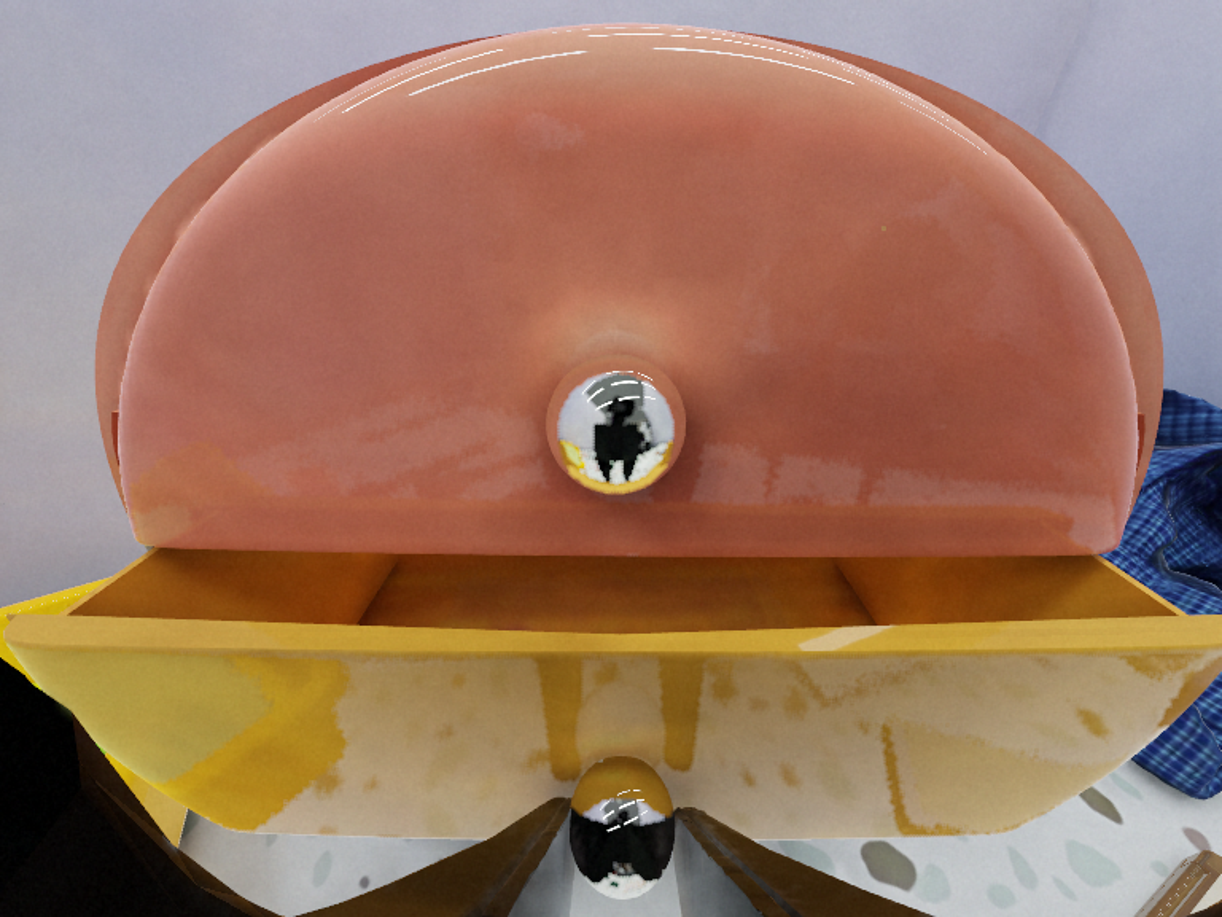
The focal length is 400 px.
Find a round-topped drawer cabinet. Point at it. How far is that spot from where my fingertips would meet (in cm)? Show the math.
Where the fingertips would meet: pixel (620, 794), depth ≈ 8.6 cm
Round-topped drawer cabinet: pixel (922, 381), depth ≈ 6.5 cm
Ahead = object depth − fingertip depth = 6.5 − 8.6 = -2.1 cm
Right of the fingertips ≈ 4.9 cm
Down from the fingertips ≈ -8.5 cm
Distance = √(ahead² + right² + down²) = √((-2.1)² + 4.9² + (-8.5)²) = 10.0 cm
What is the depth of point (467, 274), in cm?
5.8
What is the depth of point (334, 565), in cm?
14.8
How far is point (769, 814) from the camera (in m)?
0.097
